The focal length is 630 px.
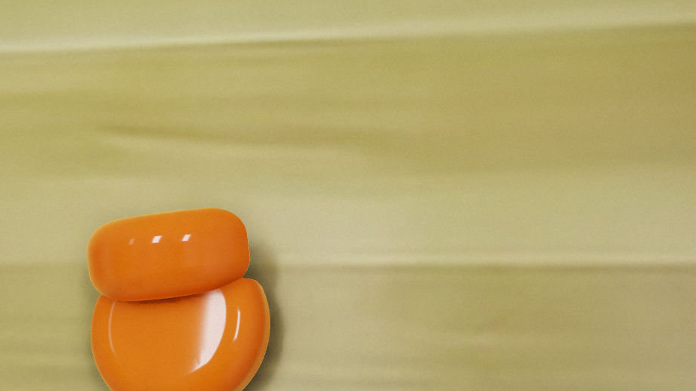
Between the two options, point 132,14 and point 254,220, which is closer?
point 254,220

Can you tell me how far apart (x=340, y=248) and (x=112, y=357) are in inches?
2.84

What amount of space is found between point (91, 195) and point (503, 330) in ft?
0.453

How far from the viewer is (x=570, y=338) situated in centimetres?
18.0

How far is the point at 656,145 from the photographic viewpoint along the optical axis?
0.654ft

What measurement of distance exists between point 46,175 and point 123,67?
0.047m

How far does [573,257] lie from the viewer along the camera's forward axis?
18.9 cm

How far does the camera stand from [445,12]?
0.224 meters

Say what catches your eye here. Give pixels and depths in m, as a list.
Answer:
- orange charging case [161, 275]: 0.157 m

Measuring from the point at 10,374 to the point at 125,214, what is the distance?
0.194 ft

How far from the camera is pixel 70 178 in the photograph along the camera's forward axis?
211 mm

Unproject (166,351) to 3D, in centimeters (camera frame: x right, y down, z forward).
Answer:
(-4.7, 4.1, 16.3)

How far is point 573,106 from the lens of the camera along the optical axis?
206 millimetres

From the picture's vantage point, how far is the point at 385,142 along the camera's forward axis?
20.7cm

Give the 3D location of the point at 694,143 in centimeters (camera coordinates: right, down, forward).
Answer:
(10.5, -1.6, 19.9)

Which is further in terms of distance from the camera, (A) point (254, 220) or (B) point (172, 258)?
(A) point (254, 220)

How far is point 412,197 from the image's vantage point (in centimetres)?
19.9
